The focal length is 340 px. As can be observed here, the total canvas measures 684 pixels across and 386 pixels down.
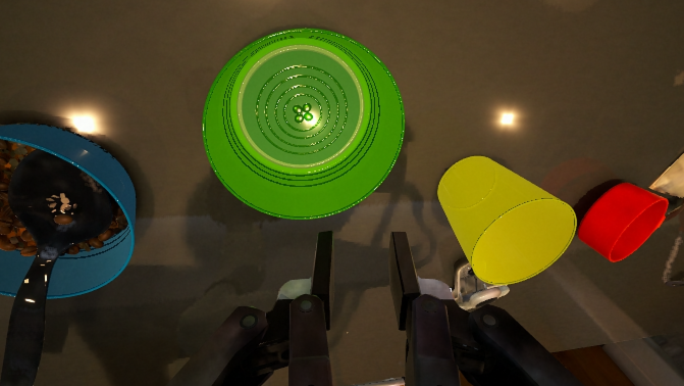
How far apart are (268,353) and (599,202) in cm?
34.1

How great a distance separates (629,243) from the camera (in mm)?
349

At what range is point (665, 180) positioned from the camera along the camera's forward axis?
0.350 m

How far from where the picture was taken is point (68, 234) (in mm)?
236

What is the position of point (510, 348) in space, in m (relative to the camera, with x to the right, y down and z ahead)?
(0.050, 0.046, 0.101)

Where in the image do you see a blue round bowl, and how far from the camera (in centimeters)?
[86,266], 25.0 centimeters

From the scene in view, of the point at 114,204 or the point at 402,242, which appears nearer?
the point at 402,242

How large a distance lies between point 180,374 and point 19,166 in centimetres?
19.0

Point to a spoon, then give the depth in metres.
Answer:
[31,301], 0.225 metres

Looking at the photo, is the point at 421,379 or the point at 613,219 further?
the point at 613,219

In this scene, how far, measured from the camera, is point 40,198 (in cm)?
22.8

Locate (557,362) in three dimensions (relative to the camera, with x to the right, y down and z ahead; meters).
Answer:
(0.062, 0.048, 0.098)

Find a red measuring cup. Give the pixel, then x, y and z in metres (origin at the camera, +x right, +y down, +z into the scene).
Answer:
(616,222), at (0.247, 0.026, 0.307)

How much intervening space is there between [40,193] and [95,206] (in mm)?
31

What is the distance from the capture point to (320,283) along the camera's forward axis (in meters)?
0.127

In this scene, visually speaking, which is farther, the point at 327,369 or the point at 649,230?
the point at 649,230

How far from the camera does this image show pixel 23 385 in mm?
255

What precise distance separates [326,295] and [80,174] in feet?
0.624

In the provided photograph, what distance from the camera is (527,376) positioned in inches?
3.75

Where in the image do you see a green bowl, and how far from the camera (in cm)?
(279,100), 23.3 cm

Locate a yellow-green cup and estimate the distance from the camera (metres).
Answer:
(537, 229), 0.268 metres

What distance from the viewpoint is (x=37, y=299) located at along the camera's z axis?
0.225 m
